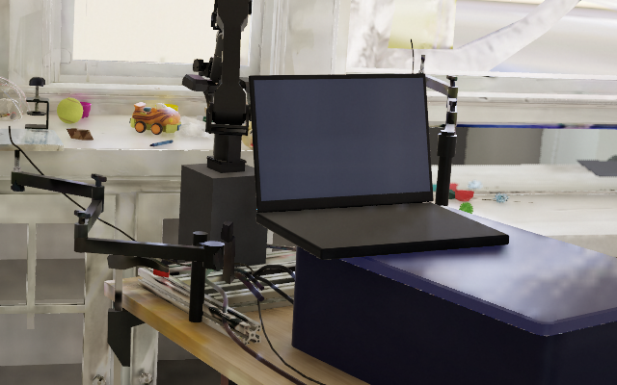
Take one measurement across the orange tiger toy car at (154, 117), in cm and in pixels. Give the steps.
Actual size ≈ 11.9 cm
Endpoints: (131, 117), (180, 119)
Apparent size = √((180 − 131)² + (119 − 117)²) = 49 px
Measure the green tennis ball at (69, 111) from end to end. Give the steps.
Actual size ≈ 6.3 cm
Endpoints: (69, 98), (69, 124)
Apparent size = 124 − 98 = 26 px
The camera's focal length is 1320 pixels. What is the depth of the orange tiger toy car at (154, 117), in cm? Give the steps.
Distance = focal length × actual size ÷ apparent size = 1320 × 11.9 ÷ 49 = 320.6 cm
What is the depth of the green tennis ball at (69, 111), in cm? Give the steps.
Distance = focal length × actual size ÷ apparent size = 1320 × 6.3 ÷ 26 = 319.8 cm
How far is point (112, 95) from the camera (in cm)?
333.7
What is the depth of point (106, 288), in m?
2.73
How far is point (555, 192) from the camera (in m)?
3.81
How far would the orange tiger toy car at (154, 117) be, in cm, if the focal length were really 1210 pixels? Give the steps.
Distance = focal length × actual size ÷ apparent size = 1210 × 11.9 ÷ 49 = 293.9 cm
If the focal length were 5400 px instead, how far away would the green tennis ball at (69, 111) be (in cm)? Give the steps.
Distance = focal length × actual size ÷ apparent size = 5400 × 6.3 ÷ 26 = 1308.5 cm
